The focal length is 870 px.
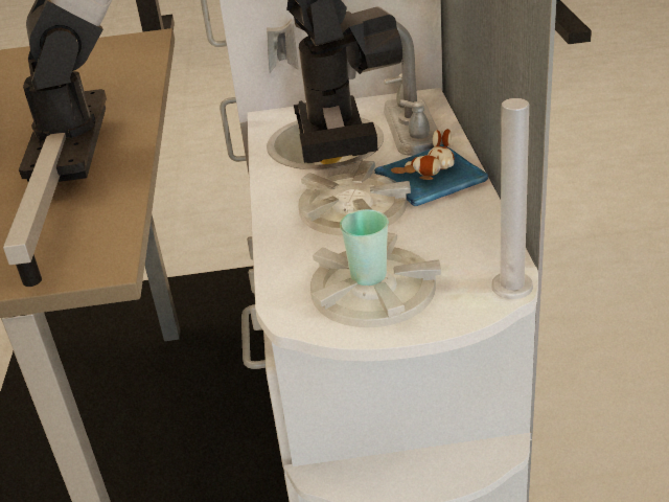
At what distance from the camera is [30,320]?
81.1 cm

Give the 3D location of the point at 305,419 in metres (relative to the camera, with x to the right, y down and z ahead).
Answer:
(-0.033, 0.192, 0.991)

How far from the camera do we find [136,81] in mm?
1203

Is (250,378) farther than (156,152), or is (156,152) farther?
(250,378)

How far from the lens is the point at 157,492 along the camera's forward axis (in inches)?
53.55

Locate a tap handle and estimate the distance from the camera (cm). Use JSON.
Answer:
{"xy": [418, 128], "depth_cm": 114.9}

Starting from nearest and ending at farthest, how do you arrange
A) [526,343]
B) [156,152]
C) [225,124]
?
[526,343] < [156,152] < [225,124]

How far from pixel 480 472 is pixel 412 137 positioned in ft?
1.446

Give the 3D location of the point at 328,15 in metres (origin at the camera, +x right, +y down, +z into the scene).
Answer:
(-0.007, -0.269, 0.996)

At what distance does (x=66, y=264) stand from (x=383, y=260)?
1.017ft

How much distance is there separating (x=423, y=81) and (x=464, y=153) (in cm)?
21.4

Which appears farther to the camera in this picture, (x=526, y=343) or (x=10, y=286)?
(x=526, y=343)

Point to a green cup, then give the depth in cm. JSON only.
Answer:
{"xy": [365, 268], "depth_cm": 88.0}

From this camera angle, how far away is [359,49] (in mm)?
1053

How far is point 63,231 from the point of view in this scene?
0.887 meters

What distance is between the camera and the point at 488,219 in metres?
1.008

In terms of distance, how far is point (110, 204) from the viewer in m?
0.924

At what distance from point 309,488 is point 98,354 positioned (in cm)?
78.0

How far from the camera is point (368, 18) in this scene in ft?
3.416
